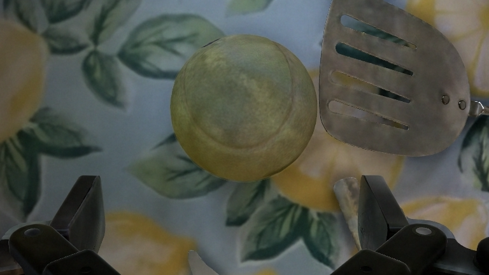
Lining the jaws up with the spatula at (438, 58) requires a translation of ten centimetres to the right and three centimetres up.
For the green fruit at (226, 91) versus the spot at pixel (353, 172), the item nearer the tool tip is the green fruit at (226, 91).
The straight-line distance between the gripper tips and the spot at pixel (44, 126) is fourteen centimetres.
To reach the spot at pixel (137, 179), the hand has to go left.
